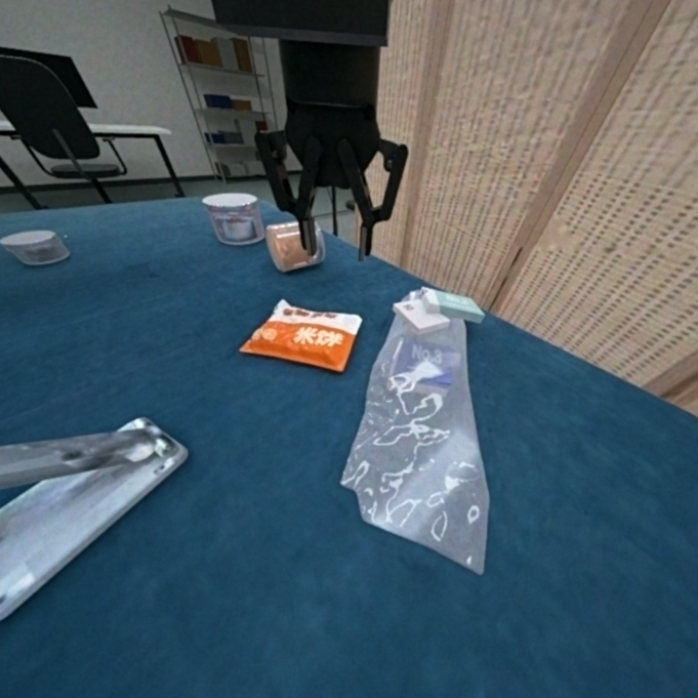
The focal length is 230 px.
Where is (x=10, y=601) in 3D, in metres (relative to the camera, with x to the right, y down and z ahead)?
(-0.176, 0.135, 0.129)

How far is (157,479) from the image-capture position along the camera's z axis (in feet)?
0.57

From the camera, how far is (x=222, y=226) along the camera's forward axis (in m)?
0.49

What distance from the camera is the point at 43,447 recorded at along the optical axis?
148mm

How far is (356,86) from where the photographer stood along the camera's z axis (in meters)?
0.18

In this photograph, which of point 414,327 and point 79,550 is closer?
point 79,550

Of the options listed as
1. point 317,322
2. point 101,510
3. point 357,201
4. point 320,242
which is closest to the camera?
point 101,510

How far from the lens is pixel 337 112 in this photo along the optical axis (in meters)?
0.20

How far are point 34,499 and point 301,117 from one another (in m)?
0.34

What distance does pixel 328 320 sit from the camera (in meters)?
0.28

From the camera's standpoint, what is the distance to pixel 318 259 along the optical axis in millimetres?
432

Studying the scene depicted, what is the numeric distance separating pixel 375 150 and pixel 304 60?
0.07 m

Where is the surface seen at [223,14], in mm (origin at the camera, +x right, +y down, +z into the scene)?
(-62, -171, 138)

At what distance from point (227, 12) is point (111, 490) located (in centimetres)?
29.0

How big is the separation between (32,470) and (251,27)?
0.871ft

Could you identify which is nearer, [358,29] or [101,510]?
[358,29]

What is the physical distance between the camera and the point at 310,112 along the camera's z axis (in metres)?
0.20
